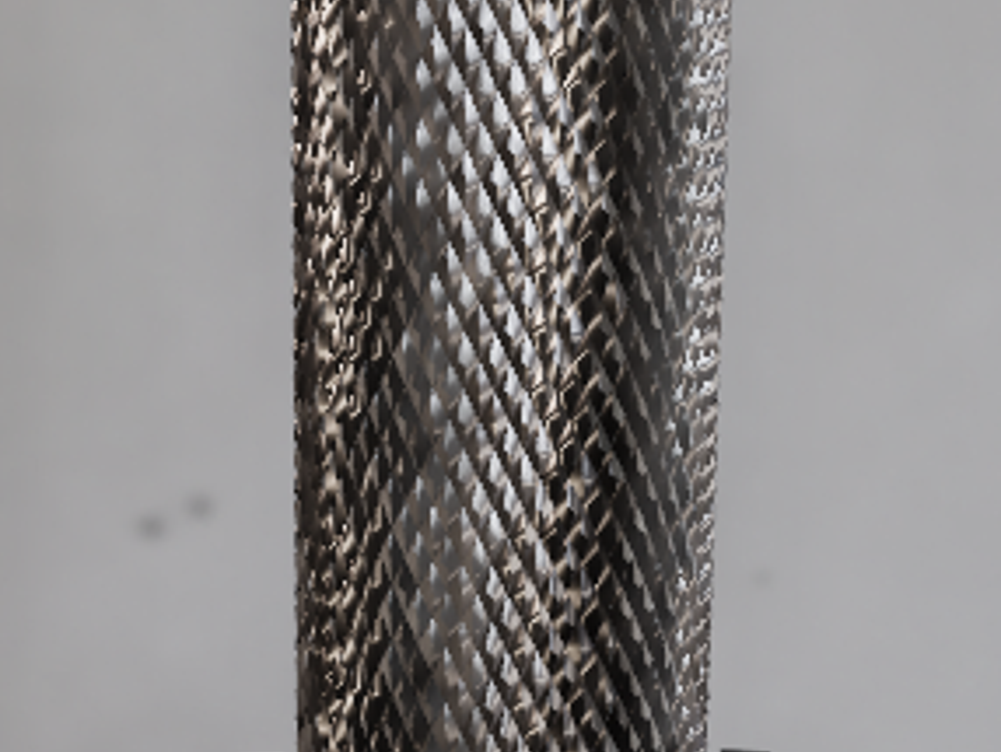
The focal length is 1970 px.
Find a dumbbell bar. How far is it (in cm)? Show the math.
Pixel: (540, 201)
Endpoints: (294, 356), (720, 356)
Span in the image = 720 - 294 = 426 px
Actual span ~ 2.4 cm
Distance from the camera = focal length * actual span / span in the image = 1970 * 2.4 / 426 = 11.1 cm
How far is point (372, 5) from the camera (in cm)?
10.3
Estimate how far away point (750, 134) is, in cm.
17.7
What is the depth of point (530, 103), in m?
0.102
